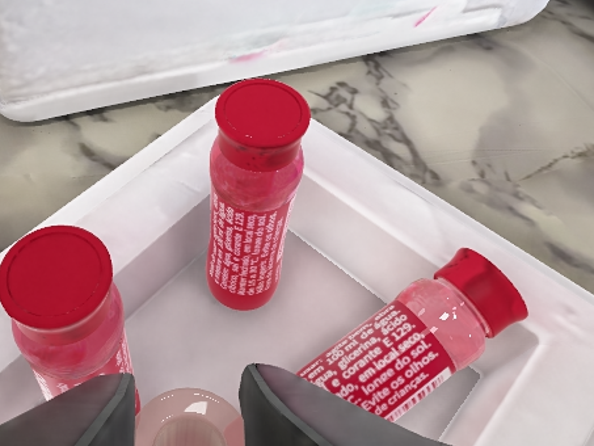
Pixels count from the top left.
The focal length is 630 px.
(1) Camera-to-point at [276, 261] range (centimetres)? Round it. Leave out the unit.
Solution: 15
(2) At what distance from the camera does the point at [151, 21] appear (centimetres)? Round it. Leave out the unit.
Solution: 19
(3) Give me the range from the camera to the point at [75, 231]. Give it in centimetres. Round it. Leave out the unit.
Solution: 10
(4) How far back from the lens is the red vial at [240, 274] (centimetres)? Round it. Leave out the unit.
Solution: 15
(5) I wonder if the point at [80, 78] is further away from the camera than the point at [236, 277]. Return a boolean.
Solution: True
(6) How much distance separates the camera from the point at [352, 230] (centimetres)? Round it. Leave out the unit.
Solution: 17
(7) distance from camera to the point at [557, 298] (centimetres)? Round it. Leave out the unit.
Solution: 16
